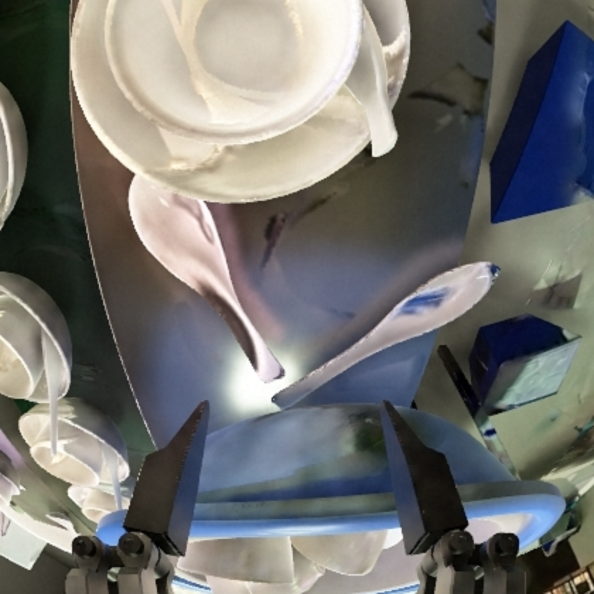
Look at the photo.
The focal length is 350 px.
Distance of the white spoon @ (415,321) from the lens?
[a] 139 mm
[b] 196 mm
b
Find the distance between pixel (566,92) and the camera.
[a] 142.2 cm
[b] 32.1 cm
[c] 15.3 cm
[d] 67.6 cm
d
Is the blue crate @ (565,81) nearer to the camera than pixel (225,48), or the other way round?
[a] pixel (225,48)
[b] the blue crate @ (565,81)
a
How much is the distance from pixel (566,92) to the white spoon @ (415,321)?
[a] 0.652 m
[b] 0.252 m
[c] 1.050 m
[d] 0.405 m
c
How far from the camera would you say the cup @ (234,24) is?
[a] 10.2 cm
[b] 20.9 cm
a
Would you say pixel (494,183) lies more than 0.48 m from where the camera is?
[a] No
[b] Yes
b
